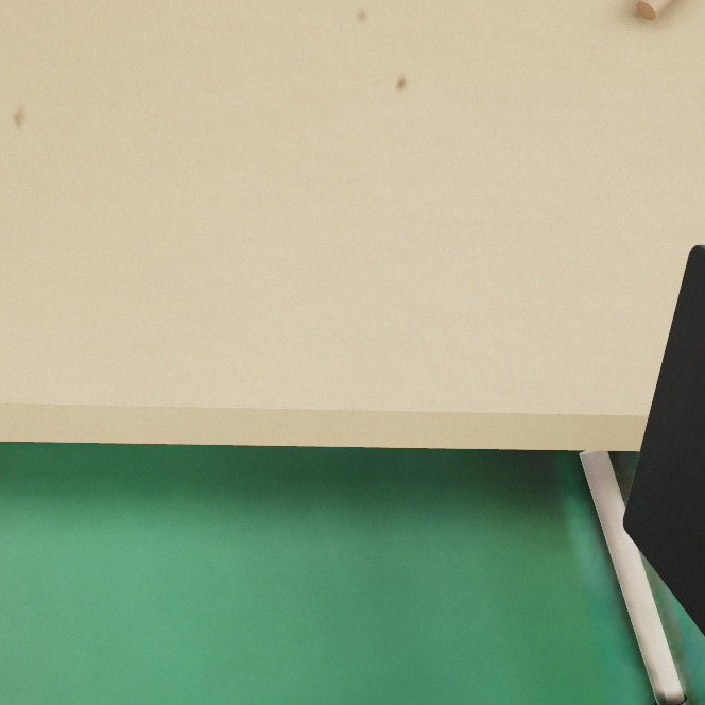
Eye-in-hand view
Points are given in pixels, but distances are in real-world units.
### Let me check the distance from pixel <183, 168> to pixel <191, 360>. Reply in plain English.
Straight-line distance, pixel <183, 168> to pixel <191, 360>: 2.2 inches.

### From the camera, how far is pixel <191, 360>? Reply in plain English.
Seen from the camera, pixel <191, 360> lies at a depth of 11.8 inches.

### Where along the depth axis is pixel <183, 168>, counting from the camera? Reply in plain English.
Pixel <183, 168> is at a depth of 11.9 inches.

